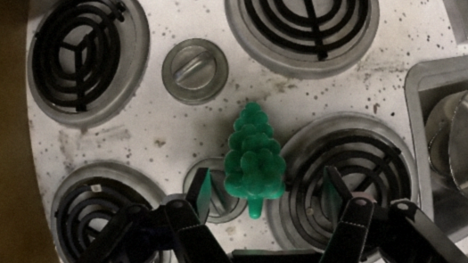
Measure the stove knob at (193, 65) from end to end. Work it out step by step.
Physical span ≈ 3.6 cm
Endpoints: (193, 45), (193, 91)
Apparent span = 91 − 45 = 46 px
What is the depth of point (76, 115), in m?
0.201
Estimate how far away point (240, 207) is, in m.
0.203
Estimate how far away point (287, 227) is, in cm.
20.3
